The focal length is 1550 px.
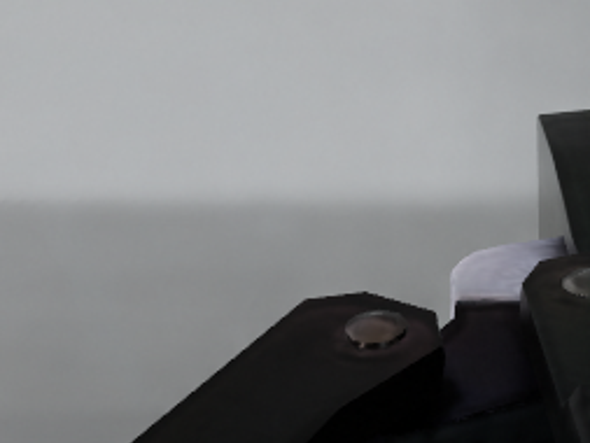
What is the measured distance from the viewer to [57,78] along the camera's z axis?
9.44 inches

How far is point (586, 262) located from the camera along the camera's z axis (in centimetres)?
13.0

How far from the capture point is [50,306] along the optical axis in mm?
277

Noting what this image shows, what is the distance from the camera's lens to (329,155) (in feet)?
0.830

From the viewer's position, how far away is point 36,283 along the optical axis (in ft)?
0.893

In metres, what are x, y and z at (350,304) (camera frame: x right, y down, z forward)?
(0.005, 0.007, 0.127)

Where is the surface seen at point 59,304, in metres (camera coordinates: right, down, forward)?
(-0.041, 0.015, 0.276)

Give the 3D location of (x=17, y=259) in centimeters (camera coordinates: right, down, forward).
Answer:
(-4.7, 0.7, 26.8)

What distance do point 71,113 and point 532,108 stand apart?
0.073m

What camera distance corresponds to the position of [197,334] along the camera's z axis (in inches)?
11.16

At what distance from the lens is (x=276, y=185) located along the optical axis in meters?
0.258

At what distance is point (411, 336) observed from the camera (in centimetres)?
12.1

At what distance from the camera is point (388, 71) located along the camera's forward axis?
0.790ft
